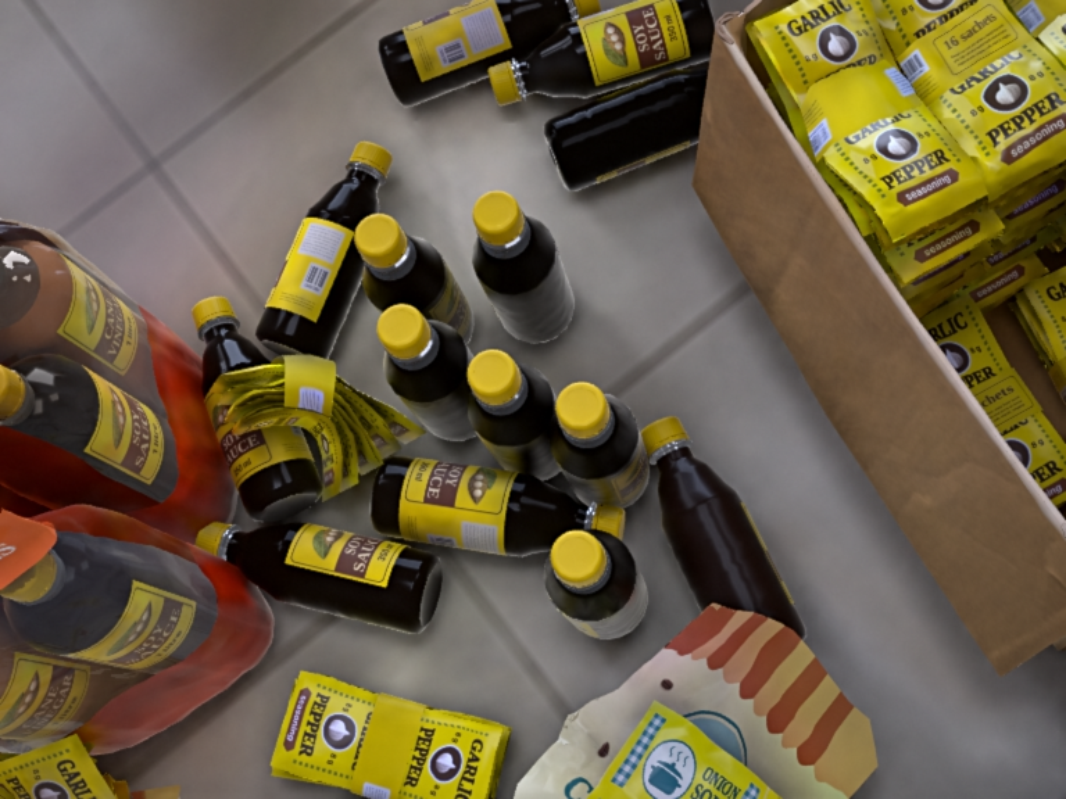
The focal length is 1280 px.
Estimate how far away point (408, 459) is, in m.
0.900
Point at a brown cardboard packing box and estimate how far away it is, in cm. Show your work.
Pixel: (872, 339)
Edge pixels: (713, 37), (1042, 649)
Apparent size = √((1042 - 713)² + (649 - 37)²) = 695 px
Physical size ≈ 39.4 cm
Distance from the camera = focal length × physical size / apparent size = 1280 × 39.4 / 695 = 72.6 cm
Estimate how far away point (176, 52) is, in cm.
108.8
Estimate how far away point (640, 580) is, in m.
0.826
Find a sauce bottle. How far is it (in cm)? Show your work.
Pixel: (430, 502)
Edge pixels: (370, 493), (592, 525)
Apparent size = √((592 - 370)² + (525 - 493)²) = 224 px
Physical size ≈ 15.5 cm
Distance from the camera = focal length × physical size / apparent size = 1280 × 15.5 / 224 = 88.6 cm
